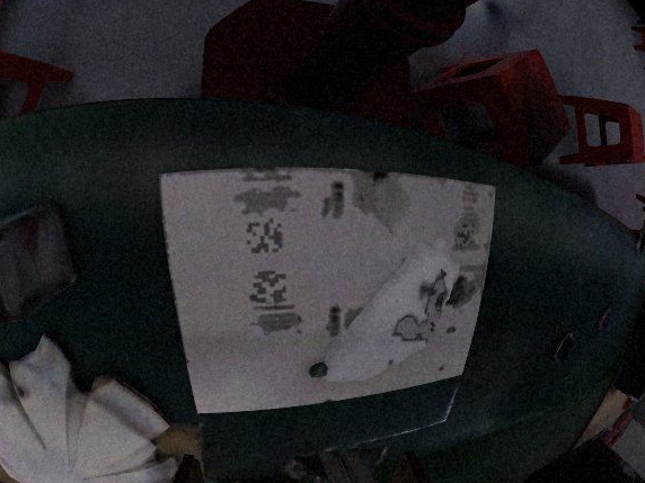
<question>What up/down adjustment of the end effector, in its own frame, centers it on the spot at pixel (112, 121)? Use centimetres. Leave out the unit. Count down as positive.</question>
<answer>-16.0</answer>
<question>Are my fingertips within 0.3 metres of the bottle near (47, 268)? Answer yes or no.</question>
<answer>Yes</answer>
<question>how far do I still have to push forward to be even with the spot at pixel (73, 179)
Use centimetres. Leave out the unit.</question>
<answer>10.6</answer>
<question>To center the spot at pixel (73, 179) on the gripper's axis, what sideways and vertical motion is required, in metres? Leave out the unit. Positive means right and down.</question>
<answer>-0.152, -0.123</answer>
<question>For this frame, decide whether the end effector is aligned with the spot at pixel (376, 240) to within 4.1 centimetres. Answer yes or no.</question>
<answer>No</answer>
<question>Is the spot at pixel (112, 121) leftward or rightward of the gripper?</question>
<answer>left</answer>
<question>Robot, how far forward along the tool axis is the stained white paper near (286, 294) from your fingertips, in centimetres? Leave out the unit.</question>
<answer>13.1</answer>
